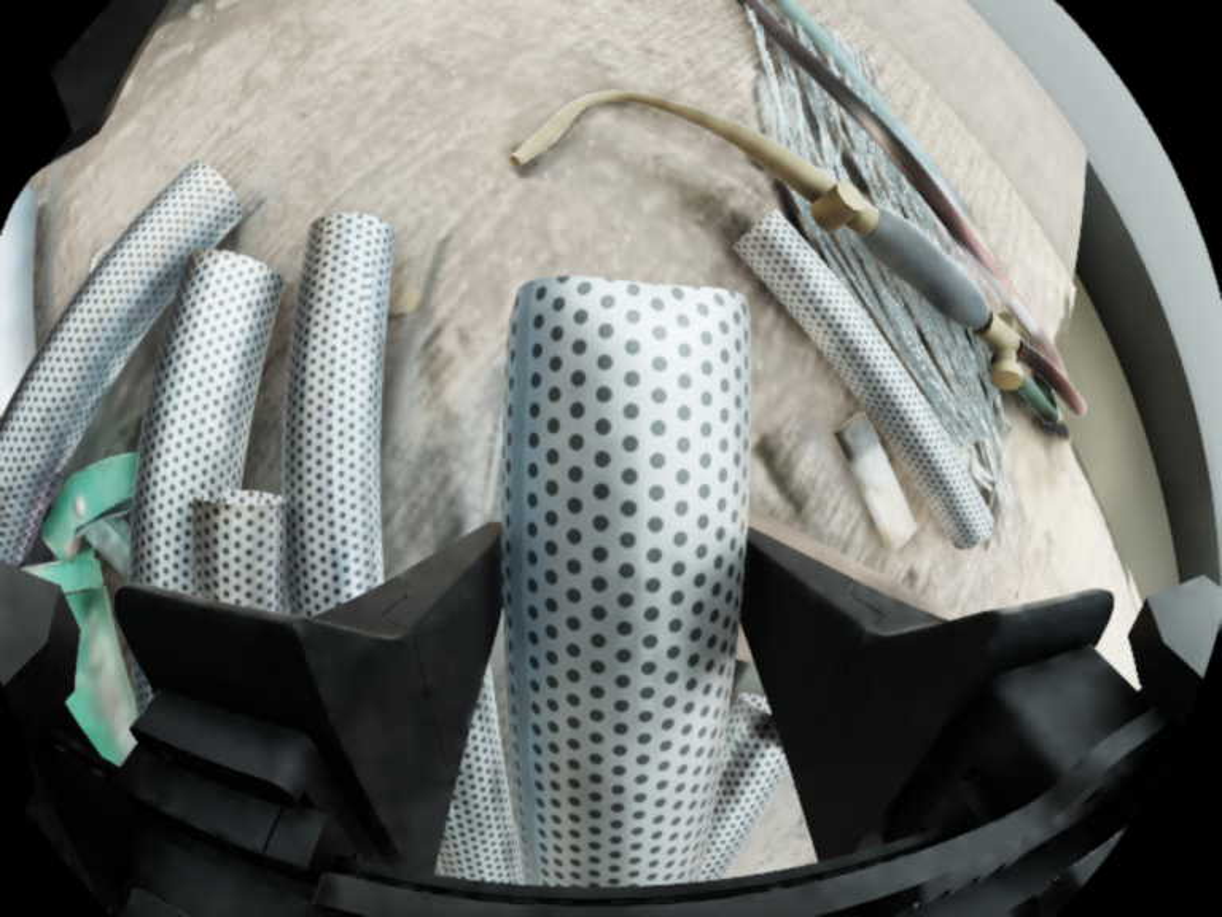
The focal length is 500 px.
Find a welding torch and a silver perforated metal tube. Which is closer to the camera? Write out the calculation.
Welding torch: at (917, 253), depth ≈ 23.9 cm
Silver perforated metal tube: at (621, 532), depth ≈ 7.9 cm
Depths: 7.9 < 23.9
Closer: silver perforated metal tube
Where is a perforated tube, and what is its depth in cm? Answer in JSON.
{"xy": [772, 249], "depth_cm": 23.0}
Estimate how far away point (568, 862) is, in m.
0.09
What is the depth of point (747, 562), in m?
0.10
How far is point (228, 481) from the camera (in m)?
0.17
